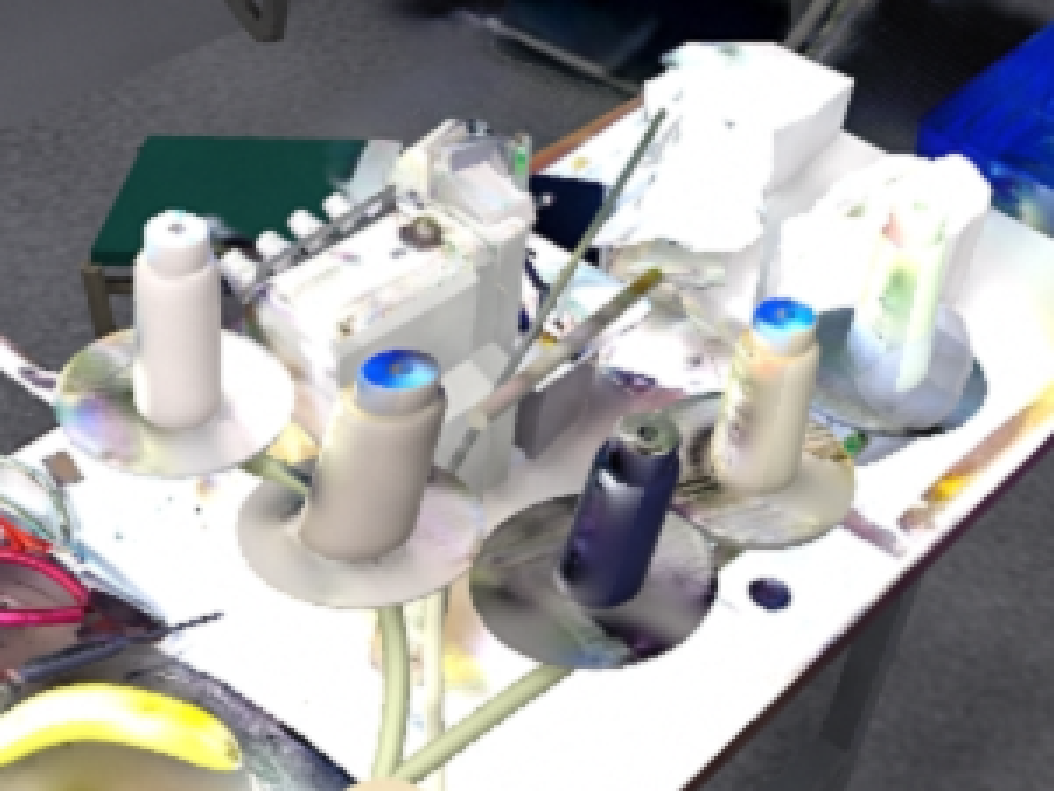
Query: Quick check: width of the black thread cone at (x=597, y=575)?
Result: About 0.047 m.
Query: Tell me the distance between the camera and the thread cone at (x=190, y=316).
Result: Approximately 0.967 m.
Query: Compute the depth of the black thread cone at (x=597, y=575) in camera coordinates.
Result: Around 0.992 m.
